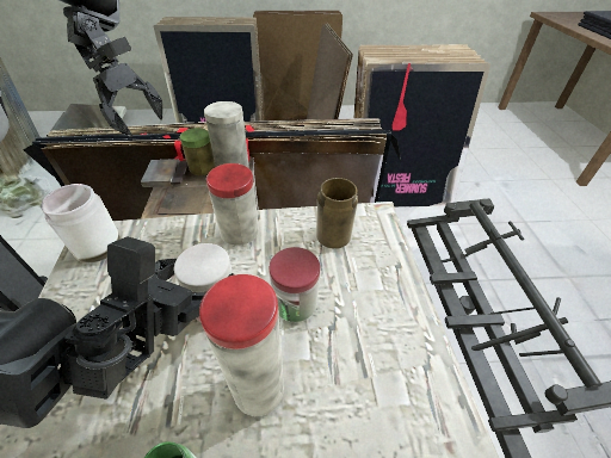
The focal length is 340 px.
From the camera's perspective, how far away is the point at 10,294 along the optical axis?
96.9 cm

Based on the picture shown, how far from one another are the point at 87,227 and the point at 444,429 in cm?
75.2

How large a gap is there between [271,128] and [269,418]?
0.89 metres

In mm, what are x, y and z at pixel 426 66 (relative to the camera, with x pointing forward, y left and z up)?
(1682, -599, 805)

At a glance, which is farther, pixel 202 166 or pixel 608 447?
pixel 608 447

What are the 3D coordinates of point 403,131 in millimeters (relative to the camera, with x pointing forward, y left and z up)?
(1854, -536, 530)

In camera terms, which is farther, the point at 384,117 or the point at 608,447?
the point at 384,117

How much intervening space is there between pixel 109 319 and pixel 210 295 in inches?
4.73

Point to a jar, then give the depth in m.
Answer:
(252, 325), 0.365 m

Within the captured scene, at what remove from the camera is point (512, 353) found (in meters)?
0.65

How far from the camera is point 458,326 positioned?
0.69 m

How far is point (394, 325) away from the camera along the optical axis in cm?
66.4

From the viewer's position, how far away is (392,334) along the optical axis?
0.65 meters

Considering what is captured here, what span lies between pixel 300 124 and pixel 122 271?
895mm

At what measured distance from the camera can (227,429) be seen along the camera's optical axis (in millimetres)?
535

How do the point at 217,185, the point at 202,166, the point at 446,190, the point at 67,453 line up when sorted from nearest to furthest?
the point at 67,453 < the point at 217,185 < the point at 202,166 < the point at 446,190

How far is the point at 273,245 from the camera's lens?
2.630ft

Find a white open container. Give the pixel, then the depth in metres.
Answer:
[75,204], 0.744 metres

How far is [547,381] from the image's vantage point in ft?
4.44
